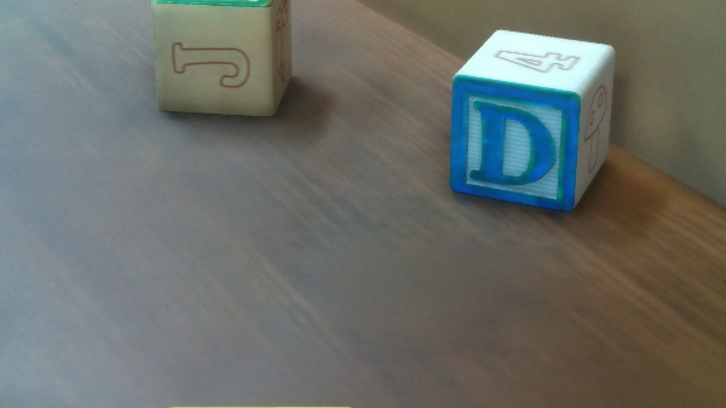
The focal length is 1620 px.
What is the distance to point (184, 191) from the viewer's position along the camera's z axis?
0.374 metres

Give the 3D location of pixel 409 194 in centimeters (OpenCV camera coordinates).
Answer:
(1.1, -0.2, 37.3)

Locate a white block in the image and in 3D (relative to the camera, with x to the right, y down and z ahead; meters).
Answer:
(531, 137), at (0.038, -0.015, 0.359)

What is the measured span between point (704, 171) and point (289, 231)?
0.325ft

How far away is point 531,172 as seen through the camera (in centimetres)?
36.3

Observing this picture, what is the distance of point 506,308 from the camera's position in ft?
1.074

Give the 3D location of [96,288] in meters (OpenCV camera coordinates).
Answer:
(-0.055, 0.018, 0.334)

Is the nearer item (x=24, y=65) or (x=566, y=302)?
(x=566, y=302)

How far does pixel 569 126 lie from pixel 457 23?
104 millimetres

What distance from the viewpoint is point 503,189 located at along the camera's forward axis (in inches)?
14.49

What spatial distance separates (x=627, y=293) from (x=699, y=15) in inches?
2.88

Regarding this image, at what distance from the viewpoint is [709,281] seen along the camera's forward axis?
337mm

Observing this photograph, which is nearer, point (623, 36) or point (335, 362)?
point (335, 362)

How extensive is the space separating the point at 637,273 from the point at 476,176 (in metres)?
0.048

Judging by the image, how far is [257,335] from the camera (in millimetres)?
318

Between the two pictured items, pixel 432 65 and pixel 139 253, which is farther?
pixel 432 65

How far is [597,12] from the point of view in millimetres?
397

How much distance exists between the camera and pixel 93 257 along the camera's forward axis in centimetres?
34.6
